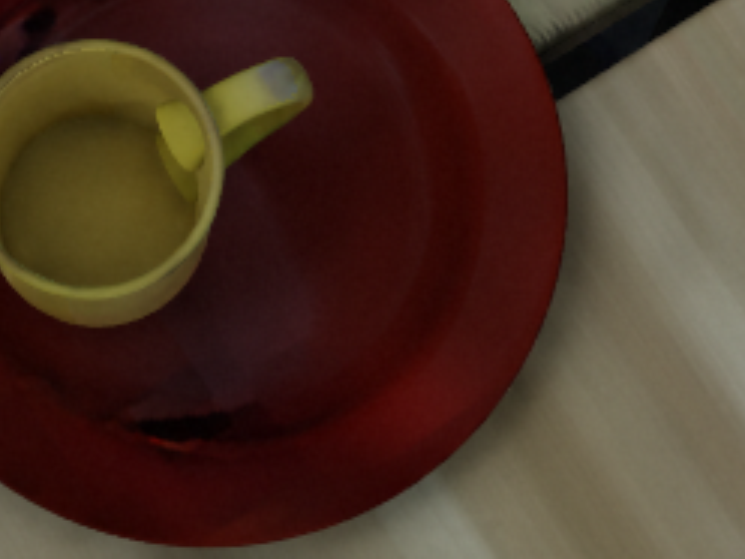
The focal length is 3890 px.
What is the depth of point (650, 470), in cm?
141.6
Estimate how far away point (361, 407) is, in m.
1.403
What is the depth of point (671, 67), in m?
1.451
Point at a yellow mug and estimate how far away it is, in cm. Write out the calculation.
Location: (70, 205)
Opposite edges: (3, 72), (213, 216)
Size in the image = √((213 − 3)² + (216 − 72)²) = 255 px
Physical size ≈ 8.8 cm
Depth = focal length × physical size / size in the image = 3890 × 8.8 / 255 = 134.2 cm
